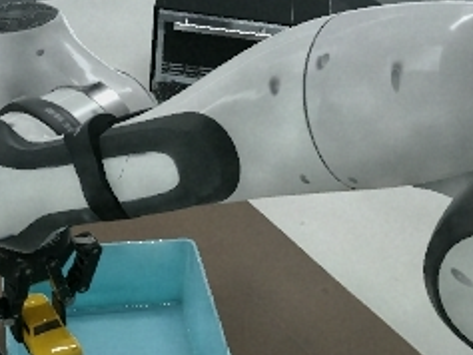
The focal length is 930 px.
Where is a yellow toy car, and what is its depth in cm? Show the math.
Location: (48, 350)
Edge pixels: (24, 344), (63, 323)
Apparent size = sqrt((63 - 24)^2 + (344 - 323)^2) = 44 px
True size ≈ 4.5 cm
Distance from the camera = focal length * true size / apparent size = 930 * 4.5 / 44 = 95.1 cm
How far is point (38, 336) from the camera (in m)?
0.94
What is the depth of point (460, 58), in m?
0.48
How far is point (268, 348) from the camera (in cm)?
119.9
